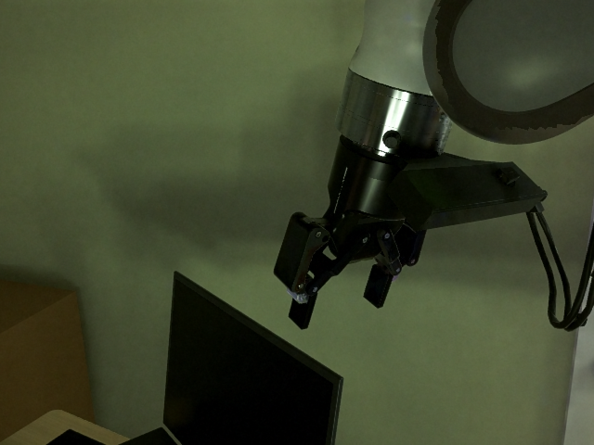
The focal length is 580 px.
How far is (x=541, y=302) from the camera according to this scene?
130.6 centimetres

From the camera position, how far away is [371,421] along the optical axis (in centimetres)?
155.4

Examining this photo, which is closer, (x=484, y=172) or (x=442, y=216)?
(x=442, y=216)

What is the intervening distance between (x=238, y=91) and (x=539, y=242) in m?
1.045

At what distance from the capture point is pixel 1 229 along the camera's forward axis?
1841mm

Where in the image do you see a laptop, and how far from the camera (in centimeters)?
[253, 385], 63.2 centimeters

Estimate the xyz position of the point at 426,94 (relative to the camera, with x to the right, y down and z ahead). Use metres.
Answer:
(0.089, -0.088, 0.398)

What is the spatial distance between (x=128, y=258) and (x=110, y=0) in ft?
2.325

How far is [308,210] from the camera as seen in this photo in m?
1.443

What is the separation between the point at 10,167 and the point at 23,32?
1.341ft

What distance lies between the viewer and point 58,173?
169.2 centimetres

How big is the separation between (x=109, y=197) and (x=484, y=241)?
1026mm

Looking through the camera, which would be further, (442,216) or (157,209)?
(157,209)

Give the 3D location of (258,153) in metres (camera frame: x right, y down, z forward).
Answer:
(-0.097, -0.173, 1.446)

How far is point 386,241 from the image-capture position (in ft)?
1.605

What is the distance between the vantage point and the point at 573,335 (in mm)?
1302

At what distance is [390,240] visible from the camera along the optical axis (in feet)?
1.612
